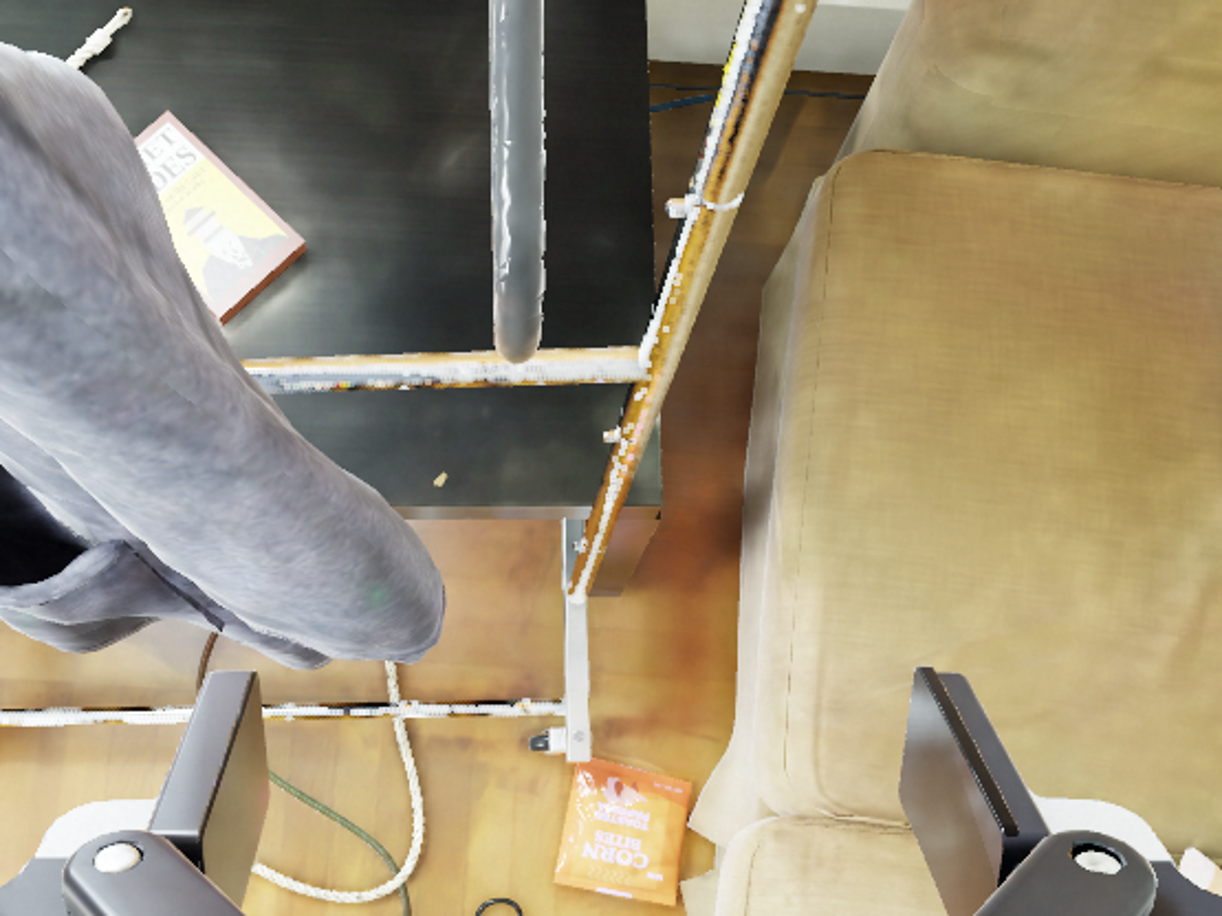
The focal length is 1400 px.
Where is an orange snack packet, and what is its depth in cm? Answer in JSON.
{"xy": [604, 815], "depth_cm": 159.0}
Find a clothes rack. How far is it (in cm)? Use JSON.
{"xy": [688, 267], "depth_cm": 66.0}
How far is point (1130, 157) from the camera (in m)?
1.325
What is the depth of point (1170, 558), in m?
1.224
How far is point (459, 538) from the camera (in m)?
1.689
